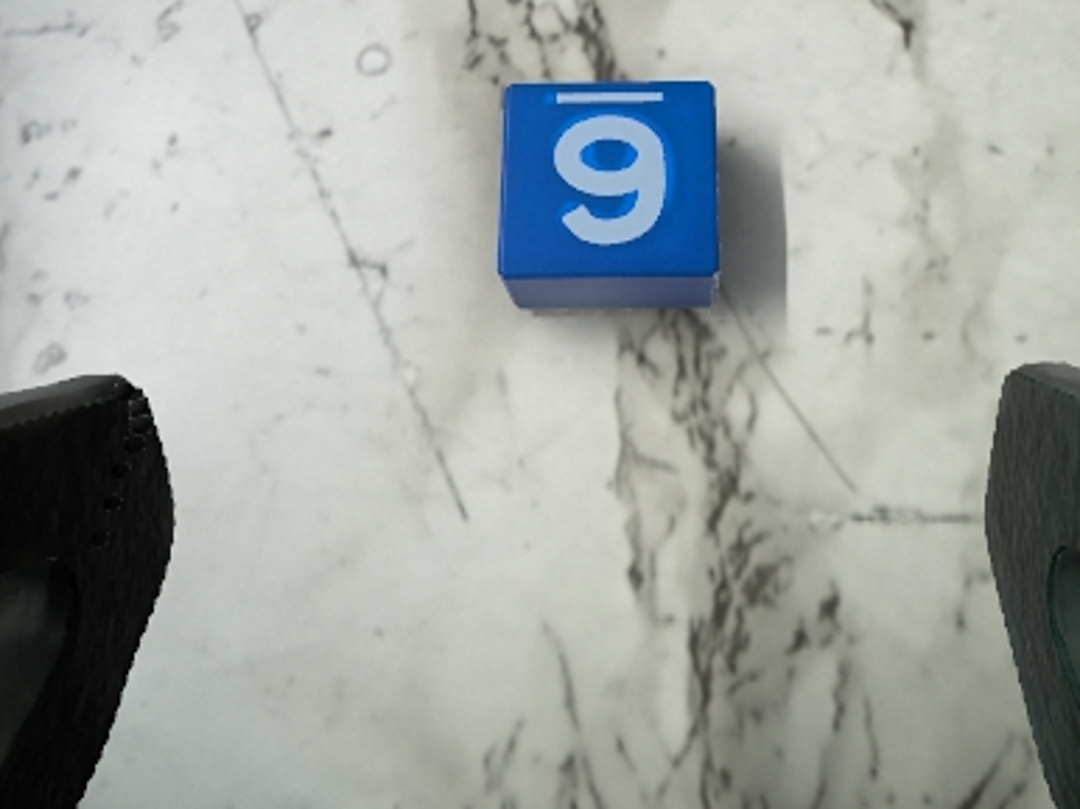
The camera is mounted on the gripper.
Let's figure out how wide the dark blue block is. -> around 1.2in
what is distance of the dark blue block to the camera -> around 5.3in
